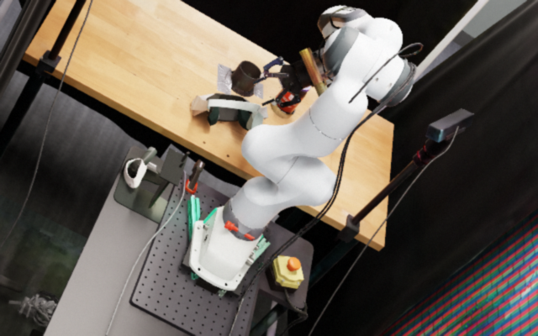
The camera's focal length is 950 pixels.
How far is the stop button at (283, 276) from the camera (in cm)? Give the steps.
True size ≈ 9.8 cm
Endpoints: (281, 292), (287, 256)
Size in the image = √((287 − 281)² + (292 − 256)²) = 36 px
Distance from the camera = focal length × true size / size in the image = 950 × 9.8 / 36 = 258.6 cm
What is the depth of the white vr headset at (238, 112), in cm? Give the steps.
True size ≈ 22.6 cm
Endpoints: (191, 106), (268, 116)
Size in the image = √((268 − 191)² + (116 − 106)²) = 78 px
Distance from the camera = focal length × true size / size in the image = 950 × 22.6 / 78 = 275.3 cm
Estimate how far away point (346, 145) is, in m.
2.162
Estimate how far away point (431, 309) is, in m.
2.971
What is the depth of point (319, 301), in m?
3.449
